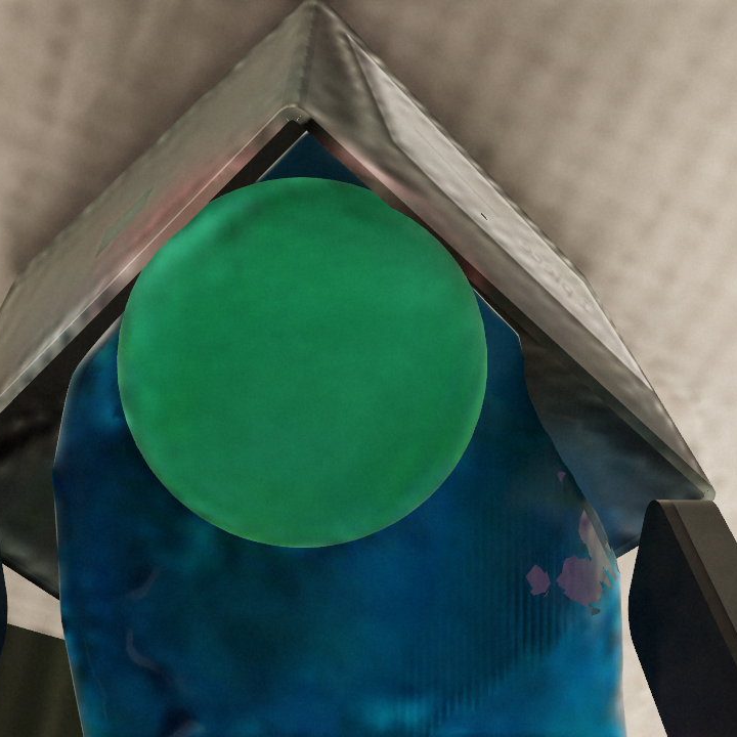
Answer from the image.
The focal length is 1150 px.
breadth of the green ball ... 5.7 centimetres
